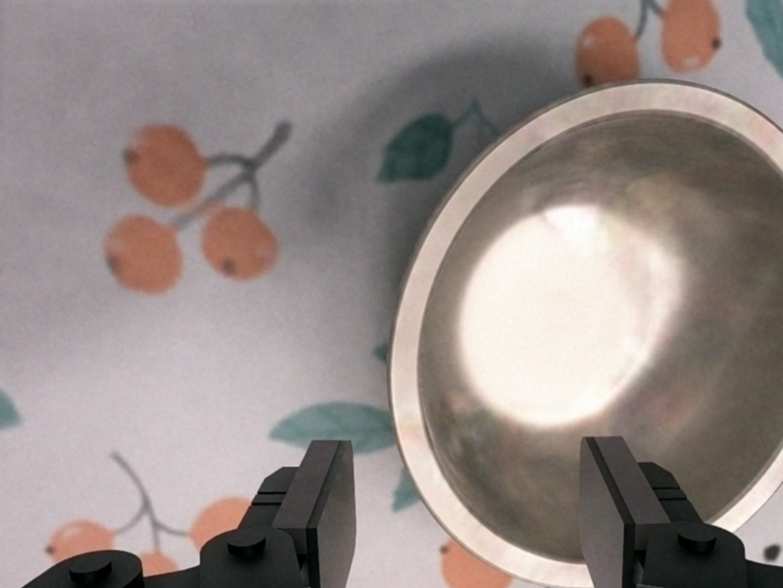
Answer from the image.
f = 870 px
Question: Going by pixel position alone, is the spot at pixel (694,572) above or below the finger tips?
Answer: below

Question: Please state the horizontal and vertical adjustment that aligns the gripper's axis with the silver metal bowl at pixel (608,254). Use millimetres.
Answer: 45 millimeters right, 24 millimeters up

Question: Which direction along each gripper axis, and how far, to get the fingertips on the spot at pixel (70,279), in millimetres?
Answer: 98 millimeters left, 26 millimeters up, 70 millimeters forward

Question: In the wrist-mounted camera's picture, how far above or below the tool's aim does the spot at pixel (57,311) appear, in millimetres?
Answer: 18 millimeters up

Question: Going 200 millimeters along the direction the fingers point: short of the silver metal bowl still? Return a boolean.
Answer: false

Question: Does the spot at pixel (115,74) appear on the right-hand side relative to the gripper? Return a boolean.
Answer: false

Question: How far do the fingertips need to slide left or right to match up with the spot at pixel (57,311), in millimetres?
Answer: 101 millimeters left

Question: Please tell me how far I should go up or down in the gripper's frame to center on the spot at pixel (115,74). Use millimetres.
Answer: 75 millimeters up

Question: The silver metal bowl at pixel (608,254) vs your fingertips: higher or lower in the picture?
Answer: higher

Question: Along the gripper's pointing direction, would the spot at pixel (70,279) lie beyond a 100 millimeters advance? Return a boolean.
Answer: false

